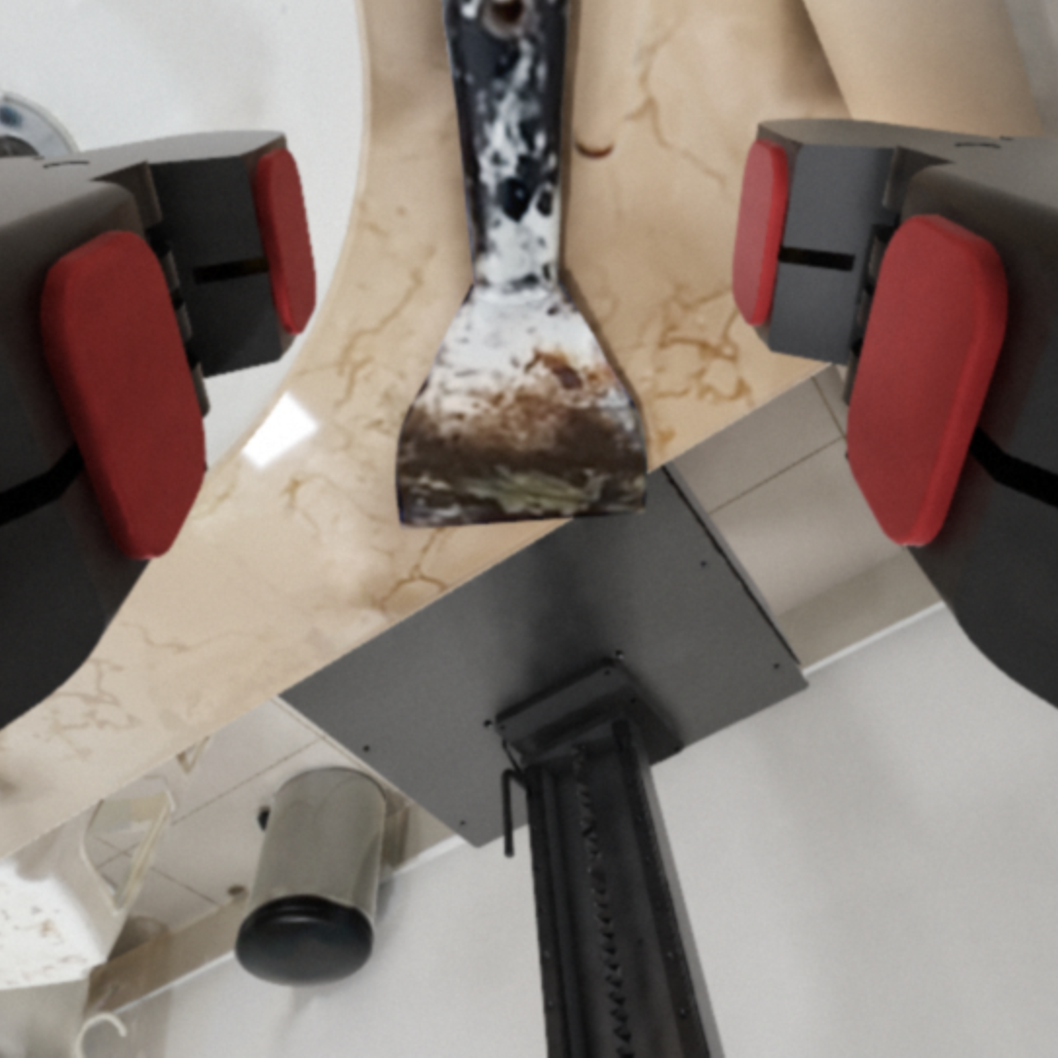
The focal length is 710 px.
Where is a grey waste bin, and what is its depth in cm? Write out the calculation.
Location: (326, 944)
Endpoints: (255, 868), (377, 884)
Apparent size = sqrt((377 - 255)^2 + (884 - 868)^2) = 123 px
True size: about 23.6 cm
Distance from the camera = focal length * true size / apparent size = 710 * 23.6 / 123 = 136.2 cm
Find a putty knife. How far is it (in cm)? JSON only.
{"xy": [501, 396], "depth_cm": 25.1}
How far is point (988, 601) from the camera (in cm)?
6.8
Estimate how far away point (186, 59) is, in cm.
31.1
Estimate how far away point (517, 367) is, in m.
0.246
